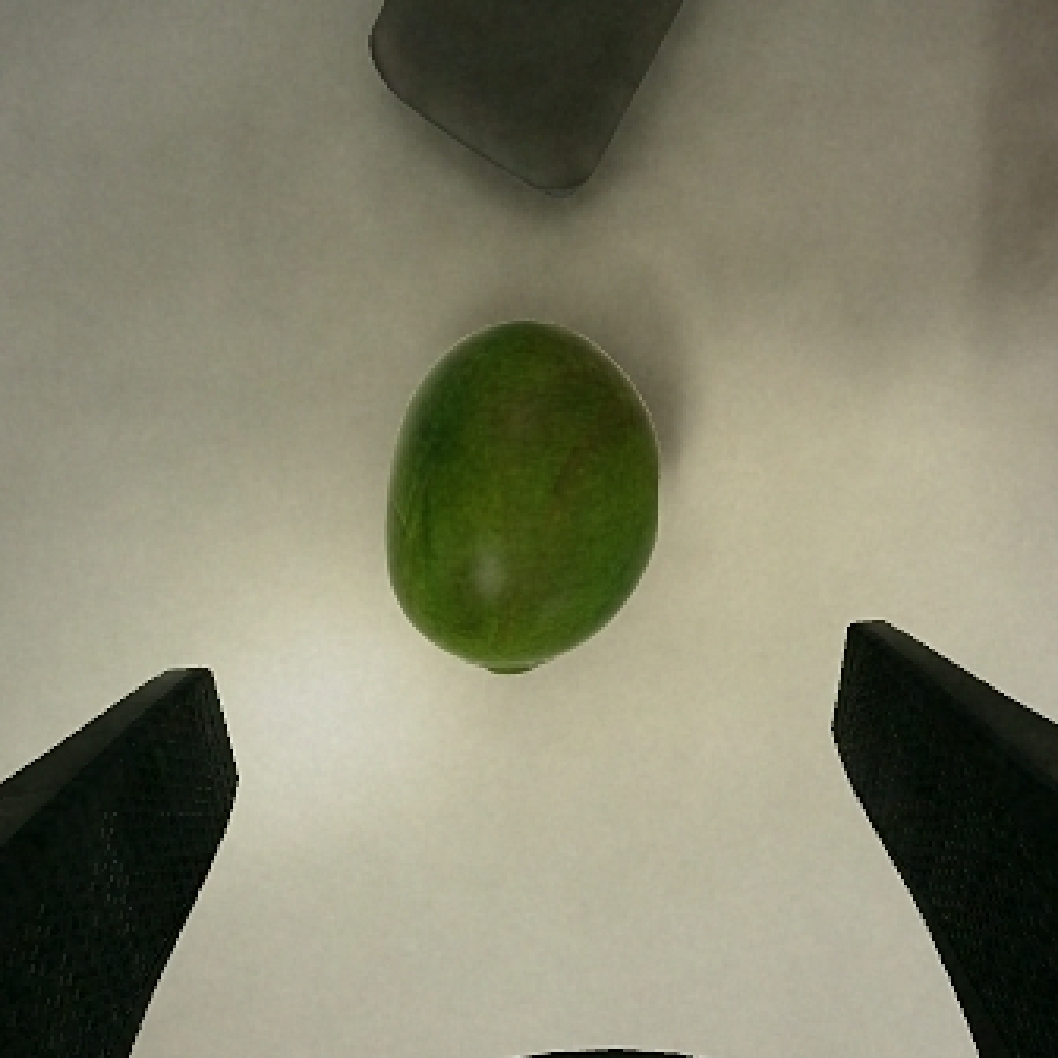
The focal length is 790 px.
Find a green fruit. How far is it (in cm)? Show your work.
Position in the image: (483, 568)
Edges: (513, 673), (531, 321)
Apparent size = √((531 − 513)² + (673 − 321)²) = 352 px
Actual size ≈ 7.9 cm
Depth = focal length × actual size ÷ apparent size = 790 × 7.9 ÷ 352 = 17.7 cm
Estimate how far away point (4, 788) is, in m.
0.080
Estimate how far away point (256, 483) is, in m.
0.215
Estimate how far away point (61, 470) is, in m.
0.208
